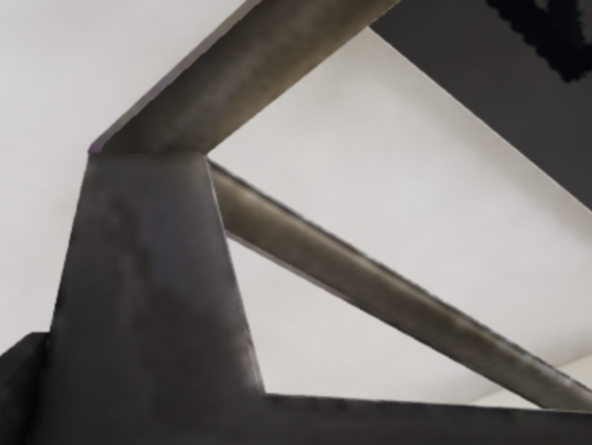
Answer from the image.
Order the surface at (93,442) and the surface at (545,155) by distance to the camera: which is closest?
The surface at (93,442).
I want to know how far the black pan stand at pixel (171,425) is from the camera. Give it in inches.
~4.0 in.
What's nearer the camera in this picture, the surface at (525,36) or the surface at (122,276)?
The surface at (122,276).
